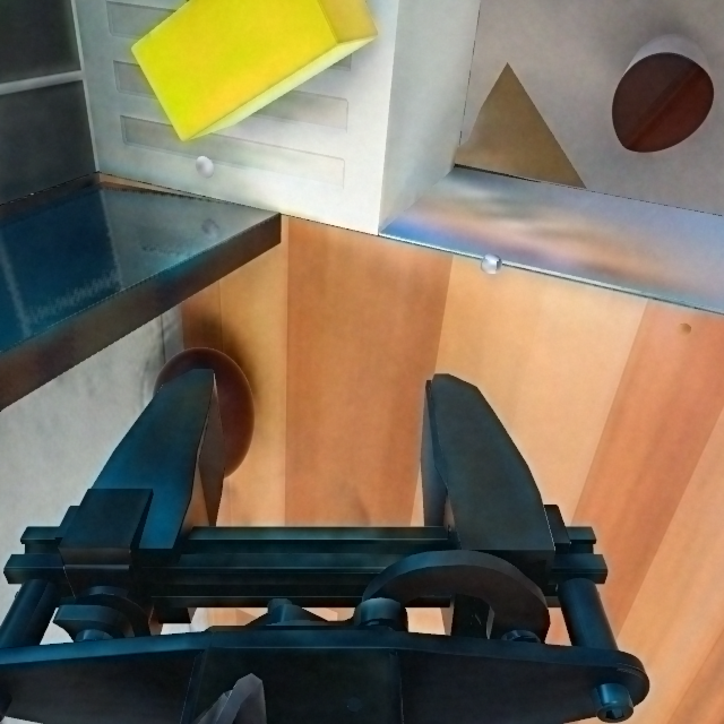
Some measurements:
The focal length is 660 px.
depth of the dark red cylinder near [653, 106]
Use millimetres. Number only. 184
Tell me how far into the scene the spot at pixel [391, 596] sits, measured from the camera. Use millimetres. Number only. 101
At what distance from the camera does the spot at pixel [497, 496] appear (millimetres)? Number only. 111
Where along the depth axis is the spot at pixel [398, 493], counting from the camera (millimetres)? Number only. 271
